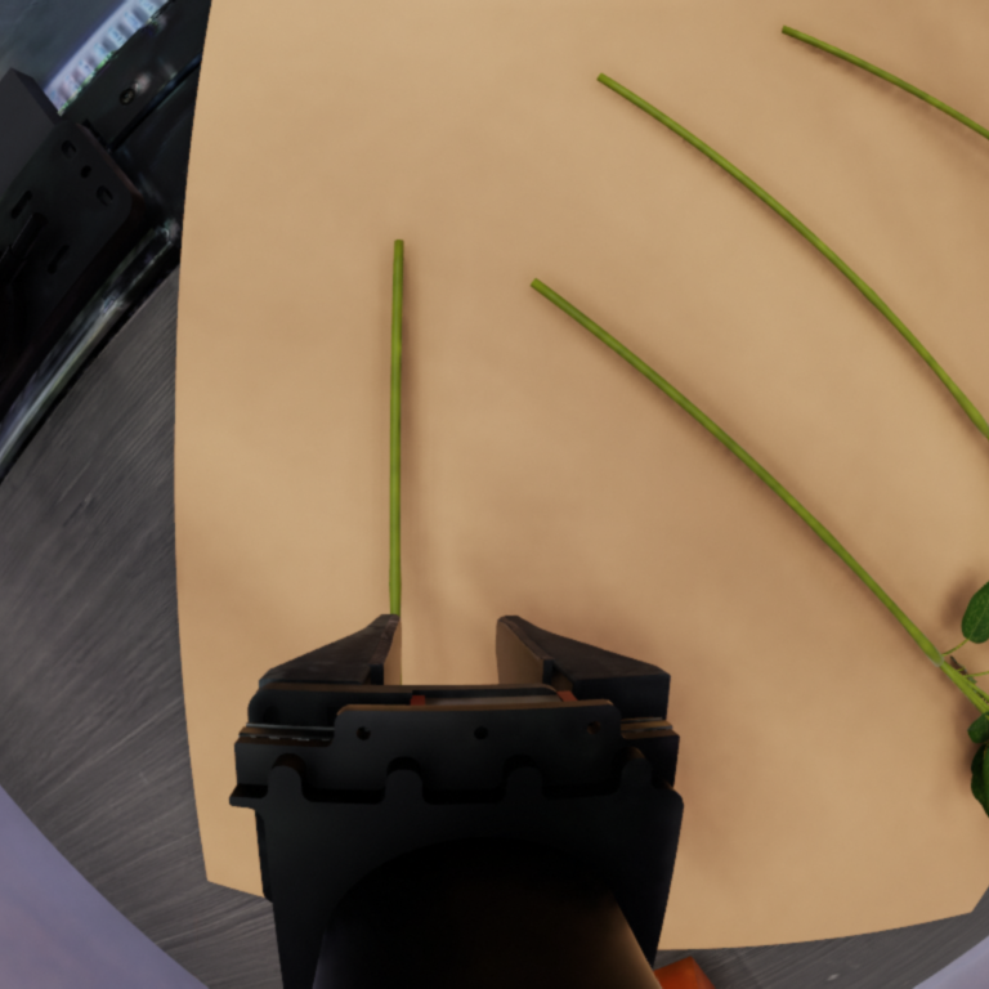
Fingertips to the spot at x=568, y=417, what's the distance? [cm] A rough figure will do.
10 cm.
Fingertips to the spot at x=690, y=600, what's the distance? [cm] A rough figure will do.
11 cm.
Fingertips to the spot at x=231, y=350, what's the distance? [cm] A rough figure will do.
15 cm.
